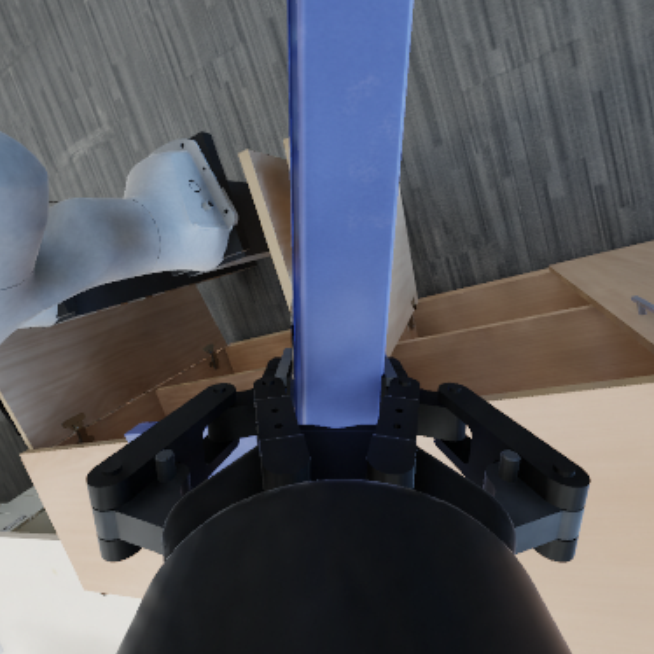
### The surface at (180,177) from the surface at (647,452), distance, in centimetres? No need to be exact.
72

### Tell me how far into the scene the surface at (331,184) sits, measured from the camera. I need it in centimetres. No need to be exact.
12

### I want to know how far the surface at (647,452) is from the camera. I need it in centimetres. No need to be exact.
43

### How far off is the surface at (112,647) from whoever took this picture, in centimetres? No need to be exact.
141

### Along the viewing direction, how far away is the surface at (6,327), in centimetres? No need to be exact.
39

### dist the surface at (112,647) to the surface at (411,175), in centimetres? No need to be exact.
201

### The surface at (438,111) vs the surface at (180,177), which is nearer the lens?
surface at (180,177)

